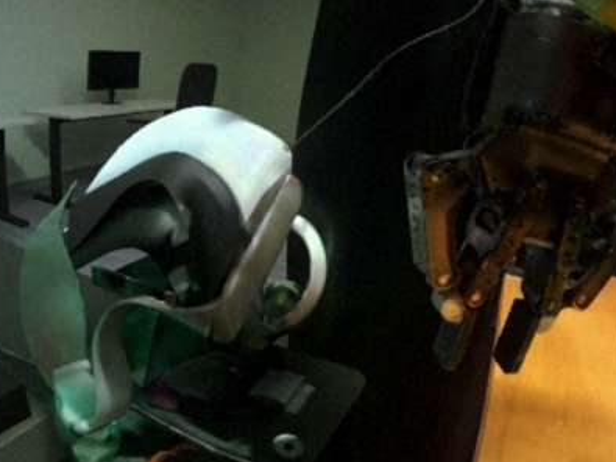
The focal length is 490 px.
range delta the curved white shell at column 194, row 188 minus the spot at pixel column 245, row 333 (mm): -94
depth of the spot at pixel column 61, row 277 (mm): 272
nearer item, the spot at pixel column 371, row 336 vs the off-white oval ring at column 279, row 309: off-white oval ring at column 279, row 309
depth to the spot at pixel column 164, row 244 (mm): 348
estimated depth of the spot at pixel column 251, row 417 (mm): 347
